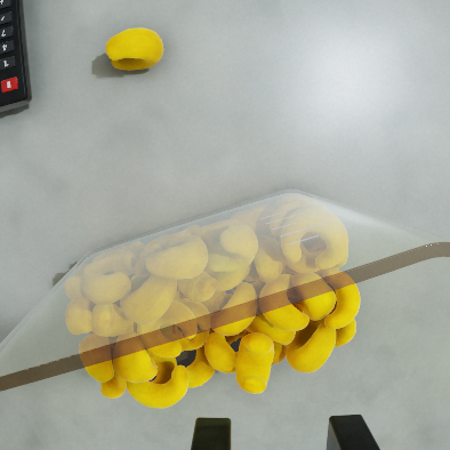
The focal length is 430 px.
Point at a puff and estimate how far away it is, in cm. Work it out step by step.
Location: (247, 361)
Edge pixels: (248, 392), (260, 332)
Size in pixels = sqrt((260 - 248)**2 + (392 - 332)**2) = 61 px
Physical size ~ 3.1 cm
Distance = focal length * physical size / size in pixels = 430 * 3.1 / 61 = 21.9 cm
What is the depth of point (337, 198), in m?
0.241
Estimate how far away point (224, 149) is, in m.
0.224
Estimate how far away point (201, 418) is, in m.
0.080
